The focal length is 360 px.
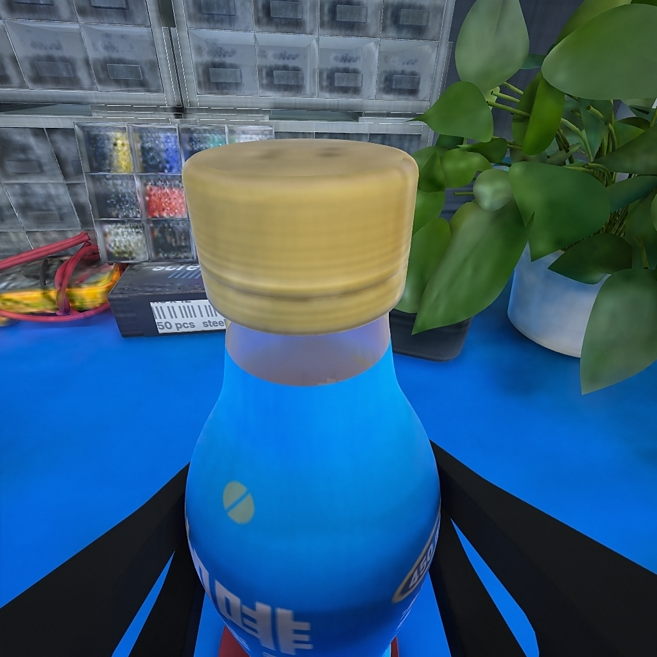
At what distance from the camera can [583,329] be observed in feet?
1.129

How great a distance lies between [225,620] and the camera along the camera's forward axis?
0.073 metres

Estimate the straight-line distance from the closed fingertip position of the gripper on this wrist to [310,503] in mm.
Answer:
57

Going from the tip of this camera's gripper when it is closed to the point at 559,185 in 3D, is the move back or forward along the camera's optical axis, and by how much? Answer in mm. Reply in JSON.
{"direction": "forward", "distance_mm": 87}

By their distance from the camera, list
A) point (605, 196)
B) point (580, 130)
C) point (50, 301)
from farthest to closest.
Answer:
point (580, 130) > point (50, 301) > point (605, 196)

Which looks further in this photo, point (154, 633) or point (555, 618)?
point (154, 633)

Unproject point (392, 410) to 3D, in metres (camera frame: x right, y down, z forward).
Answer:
(0.011, 0.014, 0.062)

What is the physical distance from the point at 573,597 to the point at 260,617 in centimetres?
4.9

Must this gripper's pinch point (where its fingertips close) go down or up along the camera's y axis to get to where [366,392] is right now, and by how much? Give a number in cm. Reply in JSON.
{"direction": "up", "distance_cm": 2.9}

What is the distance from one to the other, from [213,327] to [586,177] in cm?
33.2

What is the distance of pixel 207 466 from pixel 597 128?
1.091ft

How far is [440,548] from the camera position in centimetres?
9.0

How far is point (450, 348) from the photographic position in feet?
1.110

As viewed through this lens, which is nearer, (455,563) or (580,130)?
(455,563)

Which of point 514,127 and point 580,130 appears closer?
point 514,127

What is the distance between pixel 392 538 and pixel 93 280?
42.3 cm

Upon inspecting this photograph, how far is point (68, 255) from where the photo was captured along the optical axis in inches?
16.67

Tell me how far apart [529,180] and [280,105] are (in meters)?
0.287

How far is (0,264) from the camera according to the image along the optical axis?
37.6cm

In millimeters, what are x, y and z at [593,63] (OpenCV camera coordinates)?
(153, -153, 205)

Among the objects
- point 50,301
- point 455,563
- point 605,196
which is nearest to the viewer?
point 455,563

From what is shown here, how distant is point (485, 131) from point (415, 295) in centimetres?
11.9

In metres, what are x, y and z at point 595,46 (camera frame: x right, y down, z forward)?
(0.156, -0.165, 0.208)

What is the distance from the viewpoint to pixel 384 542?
60 mm

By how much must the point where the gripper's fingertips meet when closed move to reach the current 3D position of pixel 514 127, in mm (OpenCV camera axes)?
(143, -188, 151)

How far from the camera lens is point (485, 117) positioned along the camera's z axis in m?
0.234

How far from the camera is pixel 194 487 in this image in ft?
0.225
